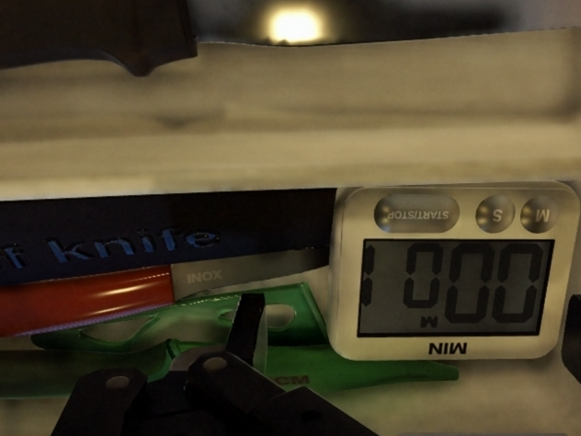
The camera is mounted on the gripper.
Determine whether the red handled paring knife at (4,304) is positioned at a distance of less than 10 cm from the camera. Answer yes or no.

no

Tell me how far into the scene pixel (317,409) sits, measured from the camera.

Somewhere near 8.8 cm.

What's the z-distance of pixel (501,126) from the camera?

17.6 cm.

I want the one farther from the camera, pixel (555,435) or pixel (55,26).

Farther: pixel (55,26)

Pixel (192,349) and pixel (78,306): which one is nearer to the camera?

It looks like pixel (192,349) is nearer.

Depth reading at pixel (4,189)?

Its depth is about 13.3 cm.

